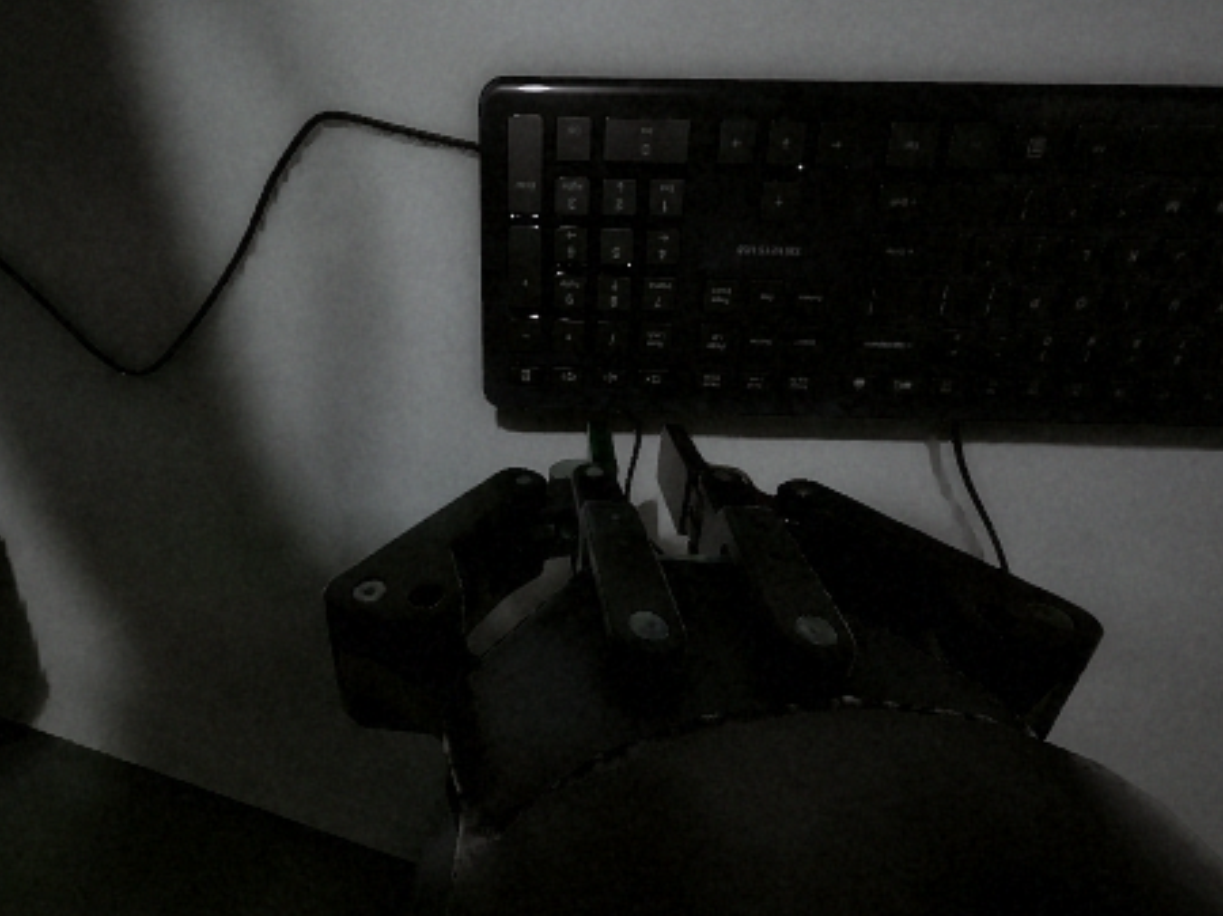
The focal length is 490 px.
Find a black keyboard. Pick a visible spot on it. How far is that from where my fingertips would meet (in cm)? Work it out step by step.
Where the fingertips would meet: pixel (634, 449), depth ≈ 17.3 cm
Black keyboard: pixel (1028, 224), depth ≈ 20.0 cm
Ahead = object depth - fingertip depth = 20.0 - 17.3 = 2.7 cm
Right of the fingertips ≈ 16.7 cm
Down from the fingertips ≈ -9.1 cm
Distance = sqrt(ahead^2 + right^2 + down^2) = sqrt(2.7^2 + 16.7^2 + (-9.1)^2) = 19.2 cm
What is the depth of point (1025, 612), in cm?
8.3
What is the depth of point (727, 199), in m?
0.201
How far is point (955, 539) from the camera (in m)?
0.273
